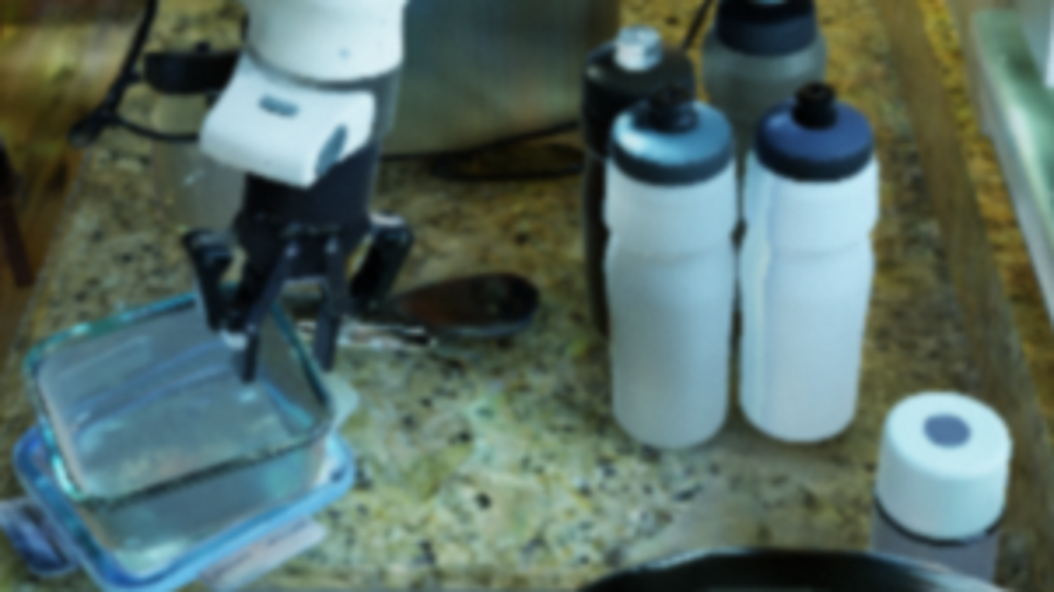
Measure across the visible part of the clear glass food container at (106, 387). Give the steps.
True span ≈ 16.4 cm
Edge pixels: (49, 460), (318, 370)
Span in the image = √((318 − 49)² + (460 − 370)²) = 284 px
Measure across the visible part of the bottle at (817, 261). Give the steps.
True span ≈ 7.4 cm
Edge pixels: (739, 257), (871, 264)
Span in the image = √((871 − 739)² + (264 − 257)²) = 132 px
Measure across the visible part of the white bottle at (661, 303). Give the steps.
True span ≈ 7.0 cm
Edge pixels: (609, 303), (731, 303)
Span in the image = 731 − 609 = 122 px
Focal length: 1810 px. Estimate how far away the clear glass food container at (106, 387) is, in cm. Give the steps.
Depth = focal length × true span ÷ span in the image = 1810 × 16.4 ÷ 284 = 104.5 cm
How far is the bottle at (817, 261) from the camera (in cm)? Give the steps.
Depth = focal length × true span ÷ span in the image = 1810 × 7.4 ÷ 132 = 101.5 cm
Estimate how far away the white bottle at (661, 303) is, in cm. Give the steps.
Depth = focal length × true span ÷ span in the image = 1810 × 7.0 ÷ 122 = 103.9 cm
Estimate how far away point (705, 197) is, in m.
0.993
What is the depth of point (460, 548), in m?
1.049
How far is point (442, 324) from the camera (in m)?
1.204
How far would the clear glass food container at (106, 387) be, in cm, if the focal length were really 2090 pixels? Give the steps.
Depth = focal length × true span ÷ span in the image = 2090 × 16.4 ÷ 284 = 120.7 cm
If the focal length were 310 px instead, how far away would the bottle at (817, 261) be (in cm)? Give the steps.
Depth = focal length × true span ÷ span in the image = 310 × 7.4 ÷ 132 = 17.4 cm
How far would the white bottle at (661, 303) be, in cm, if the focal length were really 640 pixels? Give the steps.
Depth = focal length × true span ÷ span in the image = 640 × 7.0 ÷ 122 = 36.7 cm
